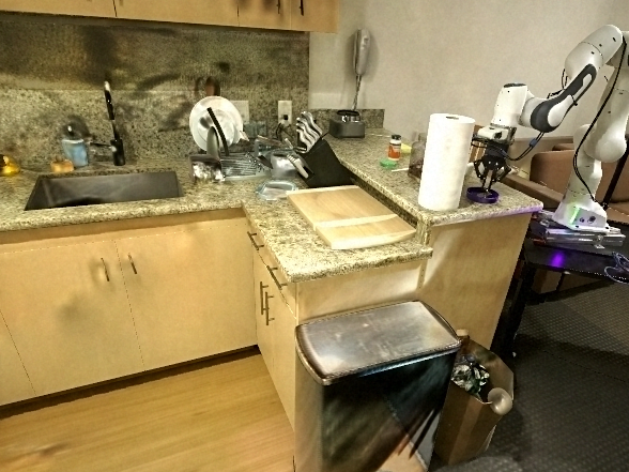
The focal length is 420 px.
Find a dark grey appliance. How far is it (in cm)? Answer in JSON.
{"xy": [350, 130], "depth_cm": 207.5}
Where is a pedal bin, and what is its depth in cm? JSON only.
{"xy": [384, 404], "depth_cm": 128.3}
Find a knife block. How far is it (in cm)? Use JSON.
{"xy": [320, 168], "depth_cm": 168.9}
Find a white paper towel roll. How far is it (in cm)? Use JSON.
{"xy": [443, 158], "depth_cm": 128.2}
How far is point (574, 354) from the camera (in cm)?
229.3
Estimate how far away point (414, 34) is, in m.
2.252
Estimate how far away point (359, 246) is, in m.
1.330
